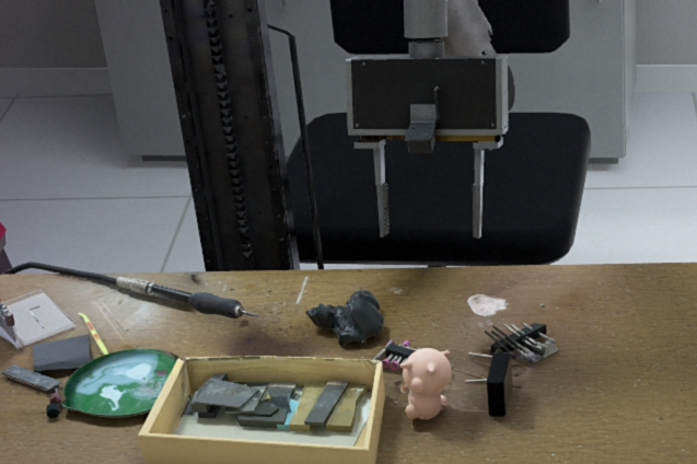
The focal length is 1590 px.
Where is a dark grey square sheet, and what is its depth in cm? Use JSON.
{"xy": [57, 354], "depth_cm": 173.7}
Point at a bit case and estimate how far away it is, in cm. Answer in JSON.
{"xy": [10, 328], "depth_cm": 176.3}
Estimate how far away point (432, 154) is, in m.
2.765
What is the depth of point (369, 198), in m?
2.642
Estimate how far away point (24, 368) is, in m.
1.717
